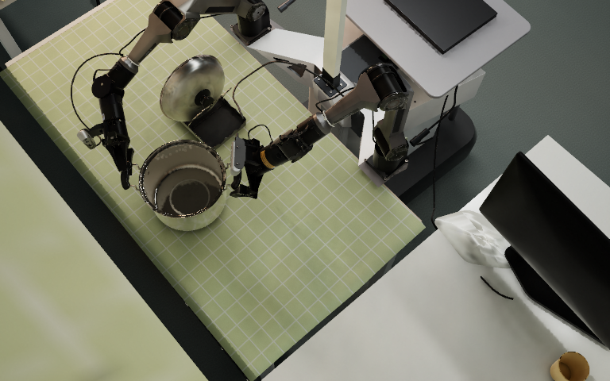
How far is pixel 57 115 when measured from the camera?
188.7 centimetres

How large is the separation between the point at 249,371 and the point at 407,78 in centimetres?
102.7

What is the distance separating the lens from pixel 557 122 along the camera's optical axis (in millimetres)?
2769

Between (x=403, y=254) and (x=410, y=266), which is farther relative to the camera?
(x=403, y=254)

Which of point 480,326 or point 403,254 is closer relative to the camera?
point 480,326

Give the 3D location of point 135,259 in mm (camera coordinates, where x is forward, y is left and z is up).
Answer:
(2491, 655, -268)

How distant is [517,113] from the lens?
2786 mm

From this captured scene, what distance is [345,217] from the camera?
1.766m

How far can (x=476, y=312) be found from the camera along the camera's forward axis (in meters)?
1.668

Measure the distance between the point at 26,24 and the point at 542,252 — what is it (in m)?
2.501

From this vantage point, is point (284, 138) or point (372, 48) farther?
point (372, 48)

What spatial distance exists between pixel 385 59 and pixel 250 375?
1.022 metres

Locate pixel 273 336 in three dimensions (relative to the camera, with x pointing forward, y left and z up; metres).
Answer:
(1.631, 0.079, -0.369)

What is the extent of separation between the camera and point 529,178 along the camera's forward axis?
1388 mm

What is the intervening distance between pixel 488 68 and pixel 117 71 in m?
1.800

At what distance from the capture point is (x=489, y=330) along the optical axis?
64.93 inches

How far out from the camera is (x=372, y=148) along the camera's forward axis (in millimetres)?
1857
